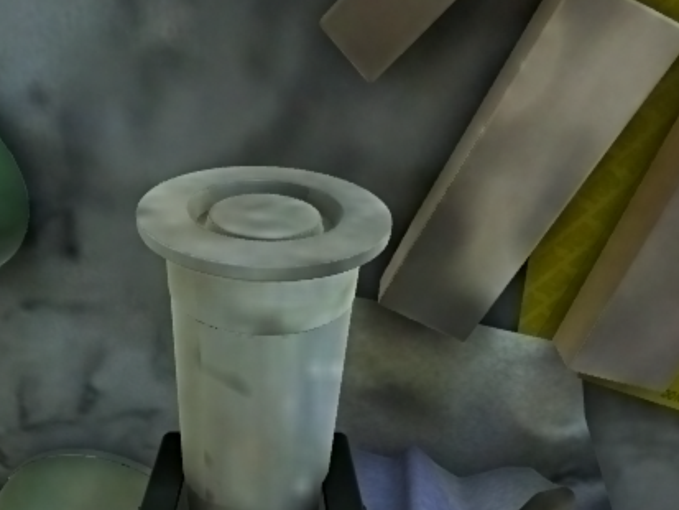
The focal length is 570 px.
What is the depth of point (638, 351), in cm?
13.4
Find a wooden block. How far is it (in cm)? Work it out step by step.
Location: (512, 196)
Edges: (467, 126), (576, 191)
Apparent size = √((576 - 467)² + (191 - 126)²) = 127 px
True size ≈ 2.7 cm
Distance from the camera = focal length · true size / apparent size = 570 · 2.7 / 127 = 12.1 cm
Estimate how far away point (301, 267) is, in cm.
6.4
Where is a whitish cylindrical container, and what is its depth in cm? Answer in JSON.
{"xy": [260, 484], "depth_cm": 9.0}
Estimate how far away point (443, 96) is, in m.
0.129
